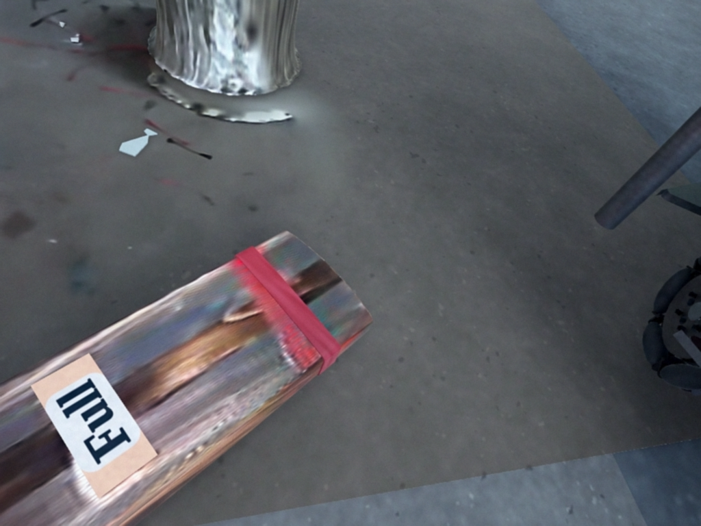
From where this photo was taken, how far away is the white paper scrap at pixel [133, 146]? Report lengths in cm.
Along the camera's viewing axis, the white paper scrap at pixel [133, 146] is 47.6 cm out.
From where this photo was taken, how far away is the cricket bat at pixel [187, 400]? Report lengths in cm.
Along the camera's viewing axis, the cricket bat at pixel [187, 400] is 28.0 cm out.
From where this photo was taken, how far away is the surface at [197, 386]? Report lengths in cm.
Along the camera's viewing axis, the surface at [197, 386] is 28.7 cm out.
From where this photo was taken, how far away is the surface at [52, 500]? Report lengths in cm.
Along the camera's viewing axis, the surface at [52, 500] is 23.5 cm out.
From where this photo was taken, how far away is the surface at [295, 371]? Report lengths in cm.
Along the camera's viewing axis, the surface at [295, 371] is 31.0 cm out.
From where this photo was taken, how far away is the surface at [220, 322]? Report lengths in cm.
Along the camera's viewing axis, the surface at [220, 322] is 31.6 cm out.
